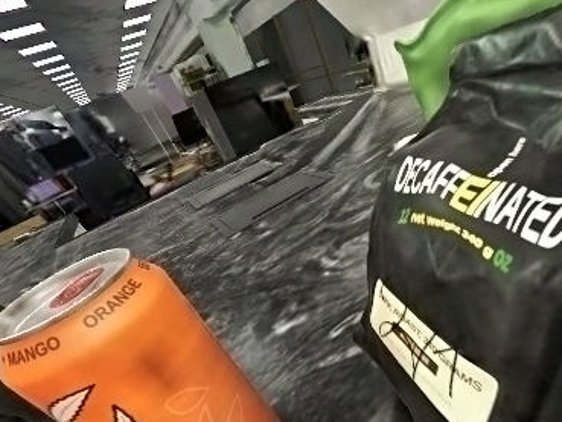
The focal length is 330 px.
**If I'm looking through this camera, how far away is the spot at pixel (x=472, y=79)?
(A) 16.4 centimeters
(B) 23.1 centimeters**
A

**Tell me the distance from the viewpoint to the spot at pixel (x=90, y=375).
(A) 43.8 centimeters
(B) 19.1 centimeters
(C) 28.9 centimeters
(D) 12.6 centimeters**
D

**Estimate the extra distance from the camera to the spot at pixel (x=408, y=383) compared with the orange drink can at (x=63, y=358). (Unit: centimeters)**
2.5 centimeters

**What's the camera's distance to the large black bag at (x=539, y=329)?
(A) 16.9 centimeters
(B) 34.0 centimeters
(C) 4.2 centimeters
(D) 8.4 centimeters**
D

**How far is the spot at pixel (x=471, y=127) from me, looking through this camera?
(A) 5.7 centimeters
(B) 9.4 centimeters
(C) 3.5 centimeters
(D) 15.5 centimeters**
D

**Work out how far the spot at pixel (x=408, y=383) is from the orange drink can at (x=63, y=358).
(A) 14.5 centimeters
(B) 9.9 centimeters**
A

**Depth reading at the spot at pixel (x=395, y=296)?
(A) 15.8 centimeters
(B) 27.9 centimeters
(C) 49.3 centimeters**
A

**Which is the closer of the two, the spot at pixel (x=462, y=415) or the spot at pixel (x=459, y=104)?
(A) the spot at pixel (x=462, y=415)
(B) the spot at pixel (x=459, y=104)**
A

